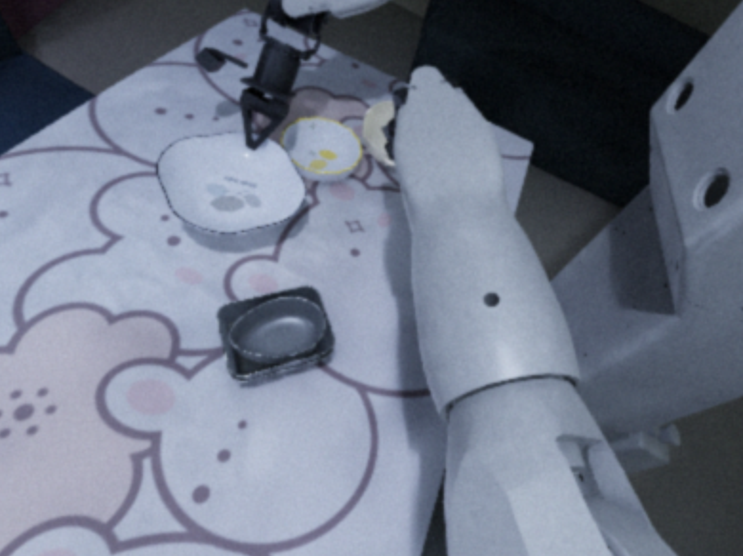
In this photo, of the yellow rimmed bowl at (326,147) and the small grey oval bowl at (275,328), the one closer to the camera is the small grey oval bowl.
The width of the small grey oval bowl at (275,328) is 0.117m.
The white leaf print dish at (197,172) has a depth from the camera of 0.655m.
